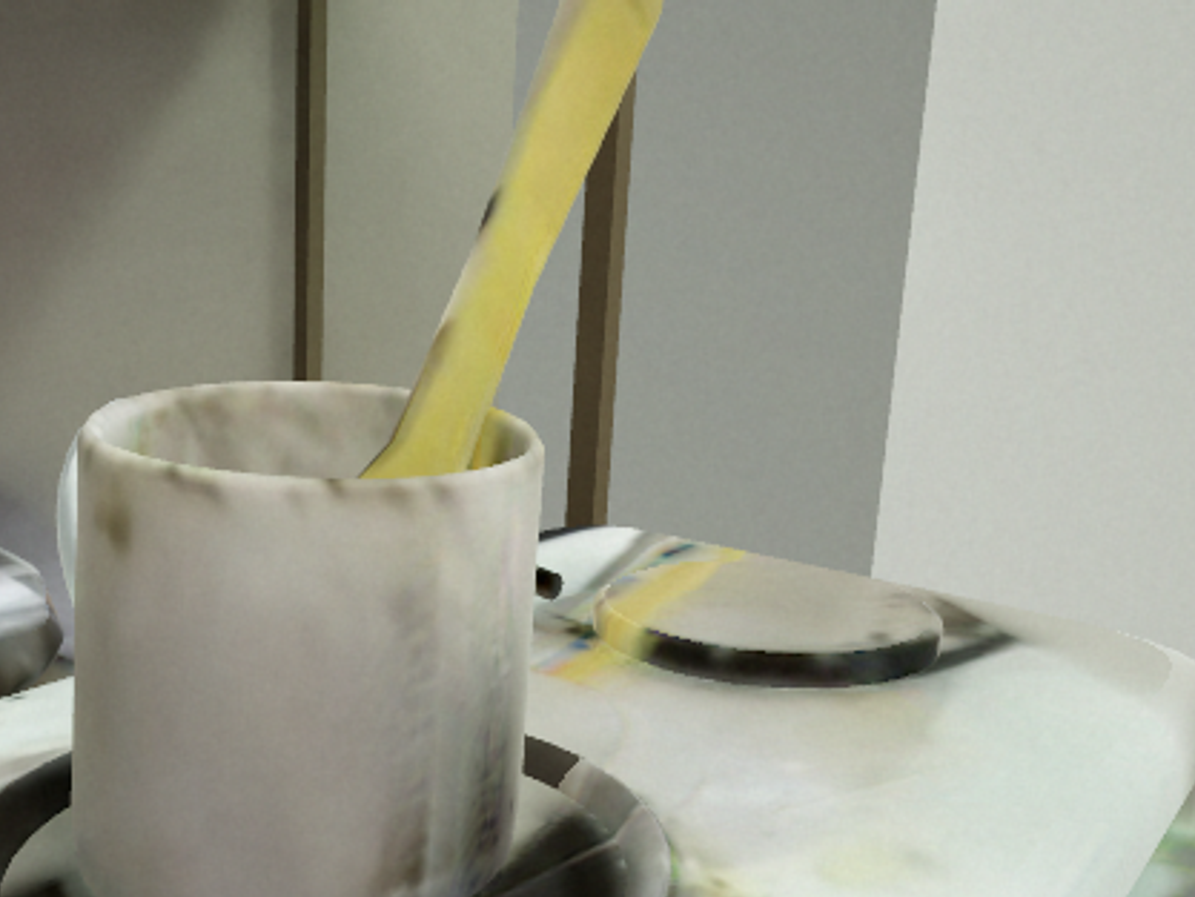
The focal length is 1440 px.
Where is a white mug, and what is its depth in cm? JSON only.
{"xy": [305, 723], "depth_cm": 21.6}
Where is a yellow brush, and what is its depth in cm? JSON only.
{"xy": [480, 310], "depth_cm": 26.4}
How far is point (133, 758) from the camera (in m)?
0.22
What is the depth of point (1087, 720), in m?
0.34
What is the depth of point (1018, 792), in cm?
29.5
